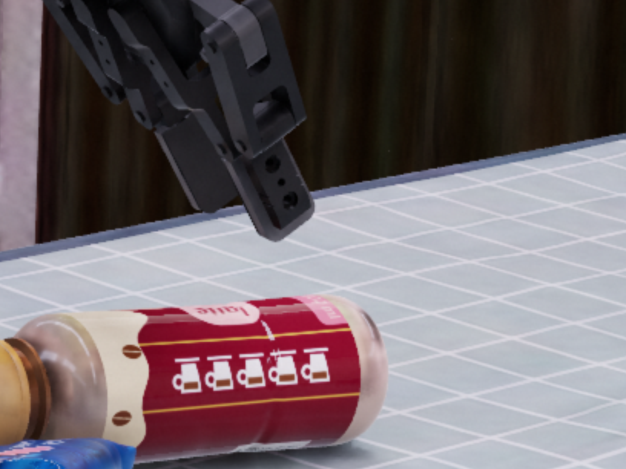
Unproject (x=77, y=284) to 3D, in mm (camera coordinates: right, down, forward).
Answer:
(-97, 20, 1947)

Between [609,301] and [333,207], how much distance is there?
179 millimetres

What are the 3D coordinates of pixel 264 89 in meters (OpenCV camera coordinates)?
(-0.016, -0.049, 1.607)

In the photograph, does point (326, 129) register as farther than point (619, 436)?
Yes

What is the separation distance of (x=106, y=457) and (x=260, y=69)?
14.1 centimetres

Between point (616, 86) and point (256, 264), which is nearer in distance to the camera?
point (256, 264)

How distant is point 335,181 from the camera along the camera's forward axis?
2578 millimetres

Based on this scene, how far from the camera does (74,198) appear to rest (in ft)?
8.438

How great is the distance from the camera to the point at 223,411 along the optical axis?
66.00 inches

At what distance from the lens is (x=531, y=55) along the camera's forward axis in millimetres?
2567

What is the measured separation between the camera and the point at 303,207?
1659 mm

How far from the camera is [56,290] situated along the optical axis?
193.6 centimetres

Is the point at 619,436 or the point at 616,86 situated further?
the point at 616,86

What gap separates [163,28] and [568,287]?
406mm

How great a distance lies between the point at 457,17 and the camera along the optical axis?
2561mm

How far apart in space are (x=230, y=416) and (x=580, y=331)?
0.272 m

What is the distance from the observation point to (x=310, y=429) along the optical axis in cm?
170.7

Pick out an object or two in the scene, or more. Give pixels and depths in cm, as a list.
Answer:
- coffee bottle (221, 388): 167.4 cm
